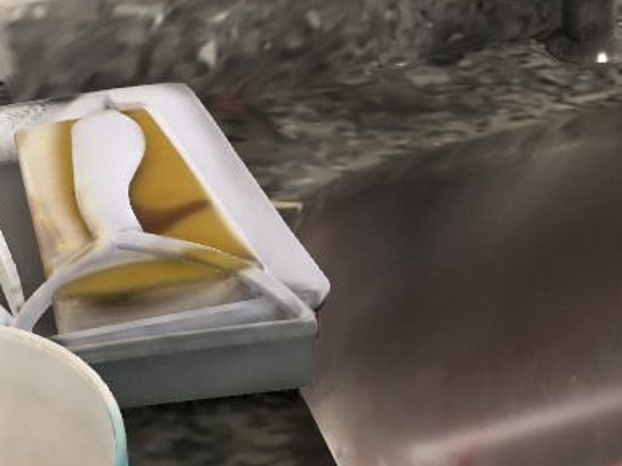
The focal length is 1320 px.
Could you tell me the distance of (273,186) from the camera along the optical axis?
60.3cm

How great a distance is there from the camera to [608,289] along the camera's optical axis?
0.707 meters

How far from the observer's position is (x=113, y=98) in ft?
2.002

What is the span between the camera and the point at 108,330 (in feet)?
1.592

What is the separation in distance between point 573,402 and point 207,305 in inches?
11.30

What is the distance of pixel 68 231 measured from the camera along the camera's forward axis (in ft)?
1.719

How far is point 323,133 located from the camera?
63.7 centimetres

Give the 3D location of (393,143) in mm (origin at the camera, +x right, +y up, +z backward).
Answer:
(39, 43, -627)

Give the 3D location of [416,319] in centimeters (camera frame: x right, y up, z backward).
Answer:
(5.3, -4.4, -67.4)

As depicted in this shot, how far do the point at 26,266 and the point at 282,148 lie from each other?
141mm

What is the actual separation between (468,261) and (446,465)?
112 mm

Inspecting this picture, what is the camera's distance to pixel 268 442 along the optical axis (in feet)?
1.554

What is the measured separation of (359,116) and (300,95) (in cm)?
3.7

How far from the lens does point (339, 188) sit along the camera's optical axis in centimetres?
60.7

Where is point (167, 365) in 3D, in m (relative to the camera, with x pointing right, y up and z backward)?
(-0.052, -0.049, -0.482)

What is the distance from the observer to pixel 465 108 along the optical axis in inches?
25.54
